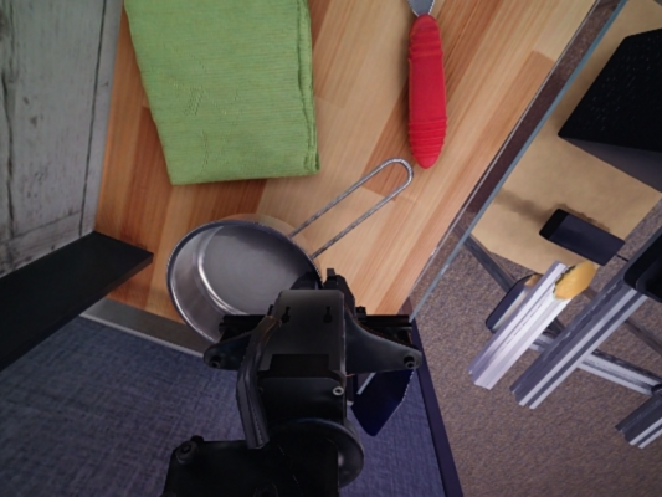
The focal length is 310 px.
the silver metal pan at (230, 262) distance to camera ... 21.8 centimeters
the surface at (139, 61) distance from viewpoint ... 18.6 centimeters
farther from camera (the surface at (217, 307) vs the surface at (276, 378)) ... the surface at (217, 307)
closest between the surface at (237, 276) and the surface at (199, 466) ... the surface at (199, 466)
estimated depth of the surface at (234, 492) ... 7.7 centimeters
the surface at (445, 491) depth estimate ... 27.4 centimeters
